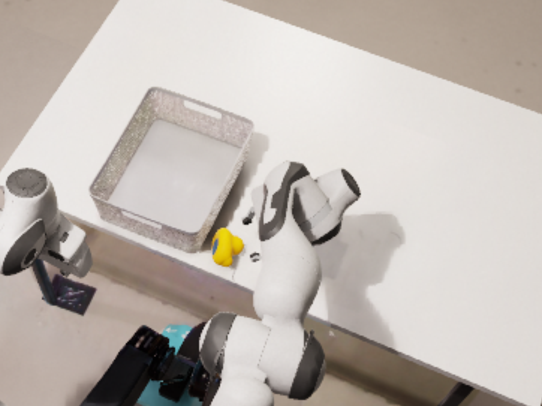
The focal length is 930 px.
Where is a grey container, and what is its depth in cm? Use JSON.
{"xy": [183, 192], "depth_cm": 223.8}
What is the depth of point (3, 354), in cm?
280.6
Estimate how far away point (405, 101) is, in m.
2.41
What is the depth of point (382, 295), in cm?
211.8
